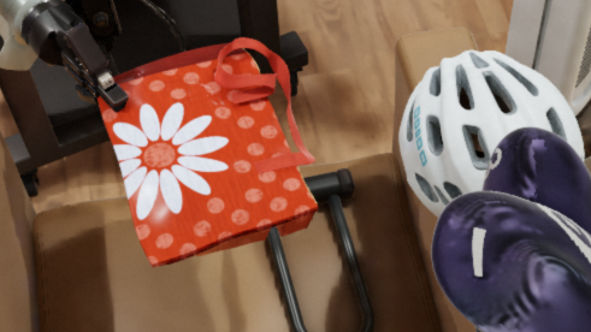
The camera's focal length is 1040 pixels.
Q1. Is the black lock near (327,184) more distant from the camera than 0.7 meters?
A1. yes

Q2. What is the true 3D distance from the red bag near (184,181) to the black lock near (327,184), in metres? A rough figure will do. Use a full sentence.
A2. Going straight from the red bag near (184,181) to the black lock near (327,184) covers 0.3 meters.

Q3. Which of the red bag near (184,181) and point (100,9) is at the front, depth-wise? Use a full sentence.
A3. Looking at the red bag near (184,181) and point (100,9), the camera sits closer to the red bag near (184,181).

